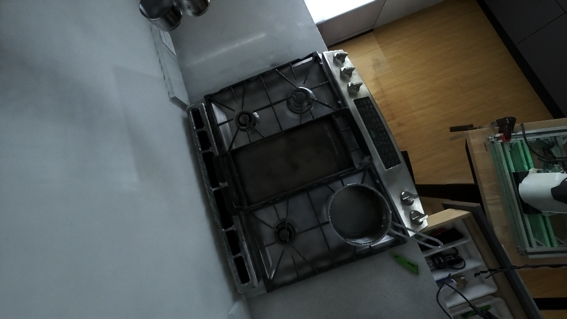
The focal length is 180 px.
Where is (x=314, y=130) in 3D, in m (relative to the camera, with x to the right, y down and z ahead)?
(0.111, -0.103, 0.645)

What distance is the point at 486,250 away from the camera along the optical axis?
26.01 inches

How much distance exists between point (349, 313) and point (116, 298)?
65.5cm

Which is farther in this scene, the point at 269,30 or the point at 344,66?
the point at 269,30

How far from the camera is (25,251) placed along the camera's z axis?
21.8 centimetres

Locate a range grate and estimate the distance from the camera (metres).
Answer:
(261,265), 0.608 metres

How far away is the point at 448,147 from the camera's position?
4.972ft

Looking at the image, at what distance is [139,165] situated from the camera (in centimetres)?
42.8

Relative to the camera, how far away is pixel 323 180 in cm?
60.1

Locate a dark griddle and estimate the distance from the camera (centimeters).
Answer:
(273, 169), 63.6 centimeters

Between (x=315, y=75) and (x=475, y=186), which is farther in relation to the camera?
(x=475, y=186)

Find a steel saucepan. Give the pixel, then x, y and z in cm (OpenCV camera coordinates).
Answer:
(350, 205), at (22.6, 15.7, 60.2)

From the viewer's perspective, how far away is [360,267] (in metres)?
0.619

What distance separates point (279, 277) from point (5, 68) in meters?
0.769

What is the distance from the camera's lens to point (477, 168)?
80.6cm

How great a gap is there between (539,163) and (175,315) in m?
1.443

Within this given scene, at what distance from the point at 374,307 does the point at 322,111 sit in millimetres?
729

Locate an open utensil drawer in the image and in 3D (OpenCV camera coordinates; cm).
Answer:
[492,256], at (76.4, 35.5, 65.0)

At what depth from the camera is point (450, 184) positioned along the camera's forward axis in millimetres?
976

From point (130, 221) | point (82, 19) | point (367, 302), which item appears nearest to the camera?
point (130, 221)

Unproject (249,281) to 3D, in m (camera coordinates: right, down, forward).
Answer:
(-0.115, 0.410, 0.600)
